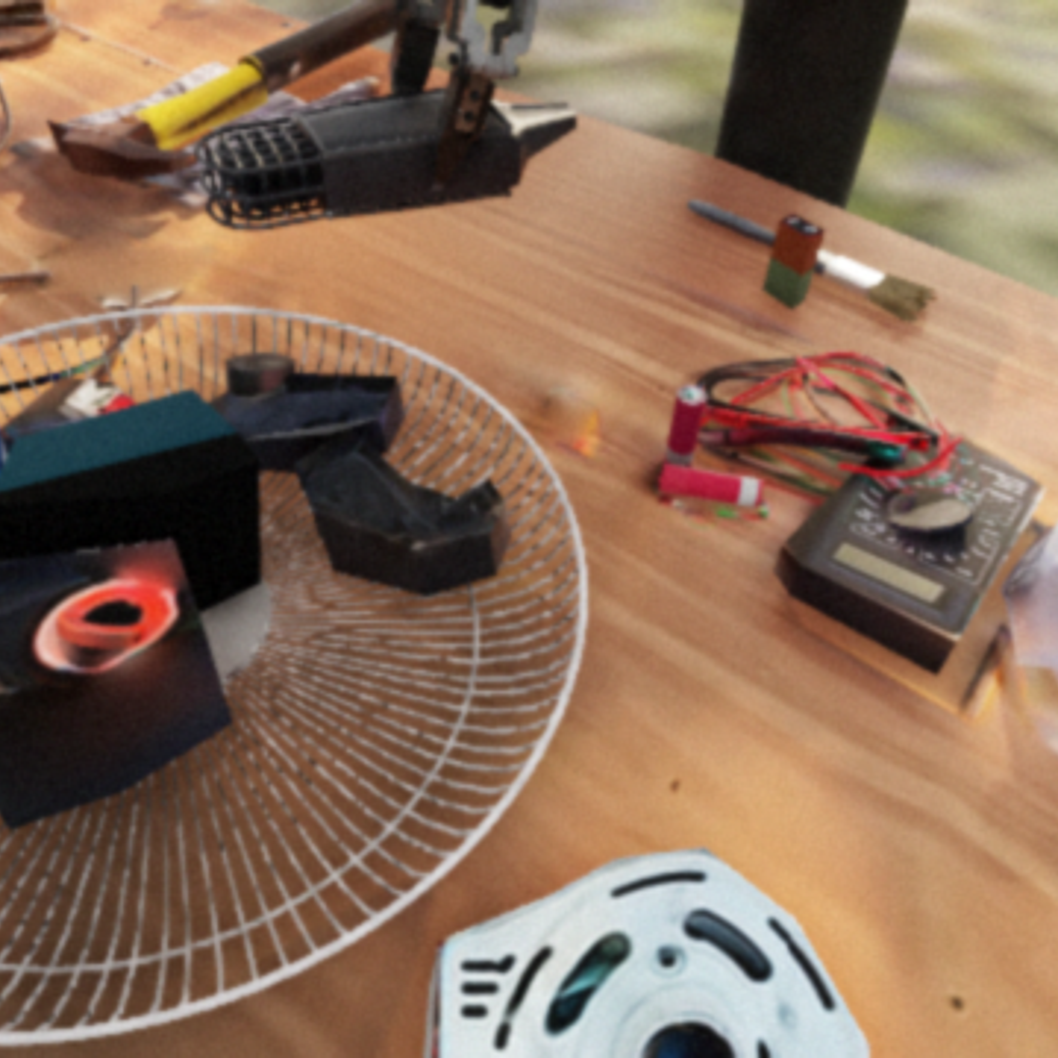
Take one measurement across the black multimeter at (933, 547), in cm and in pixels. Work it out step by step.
Physical size ≈ 7.8 cm
Opposite edges: (837, 491), (991, 581)
Size in the image = √((991 - 837)² + (581 - 491)²) = 178 px
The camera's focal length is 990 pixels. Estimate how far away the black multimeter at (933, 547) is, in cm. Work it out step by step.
Distance from the camera = focal length · physical size / size in the image = 990 · 7.8 / 178 = 43.4 cm
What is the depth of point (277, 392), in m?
0.487
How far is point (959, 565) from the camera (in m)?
0.440
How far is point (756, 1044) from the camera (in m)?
0.295
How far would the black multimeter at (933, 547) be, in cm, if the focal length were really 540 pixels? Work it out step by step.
Distance from the camera = focal length · physical size / size in the image = 540 · 7.8 / 178 = 23.7 cm
